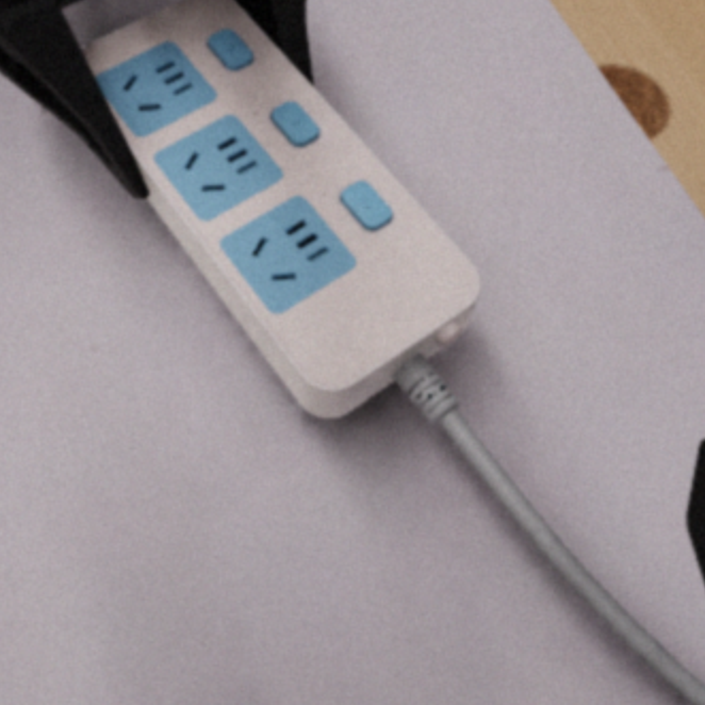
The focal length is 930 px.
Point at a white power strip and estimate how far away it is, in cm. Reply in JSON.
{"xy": [312, 292], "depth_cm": 29.6}
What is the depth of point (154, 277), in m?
0.356
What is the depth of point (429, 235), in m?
0.308
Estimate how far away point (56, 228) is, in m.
0.368
